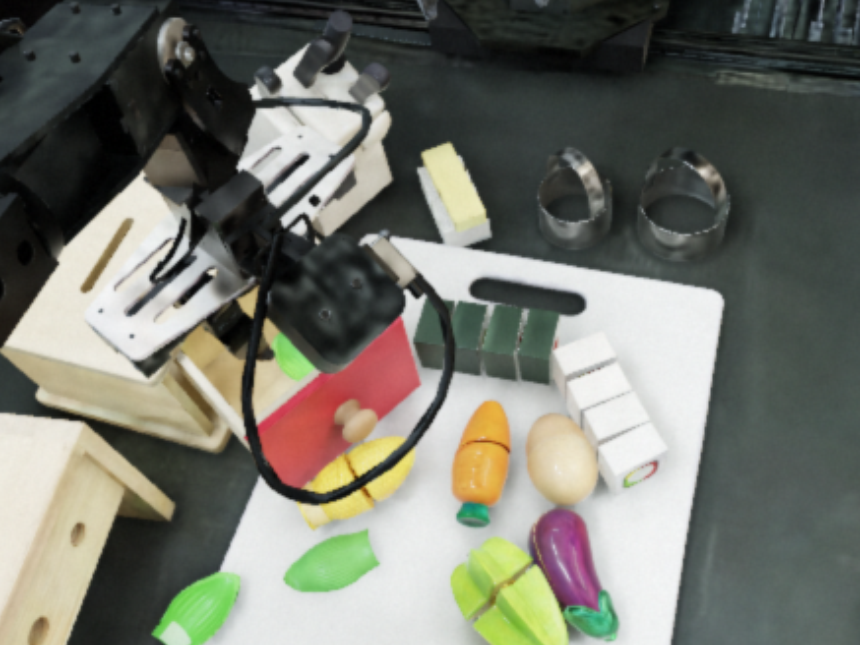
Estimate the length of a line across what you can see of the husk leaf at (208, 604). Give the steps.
True size ~ 5.5 cm
Edge pixels: (163, 641), (239, 580)
Apparent size = sqrt((239 - 163)**2 + (641 - 580)**2) = 97 px
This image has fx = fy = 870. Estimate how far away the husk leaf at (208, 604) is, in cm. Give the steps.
Depth = focal length * true size / apparent size = 870 * 5.5 / 97 = 49.3 cm
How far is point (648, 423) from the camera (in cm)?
52.7
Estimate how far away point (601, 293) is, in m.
0.62
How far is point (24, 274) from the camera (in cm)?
26.2
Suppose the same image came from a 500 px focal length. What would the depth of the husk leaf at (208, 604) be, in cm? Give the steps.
Depth = focal length * true size / apparent size = 500 * 5.5 / 97 = 28.4 cm
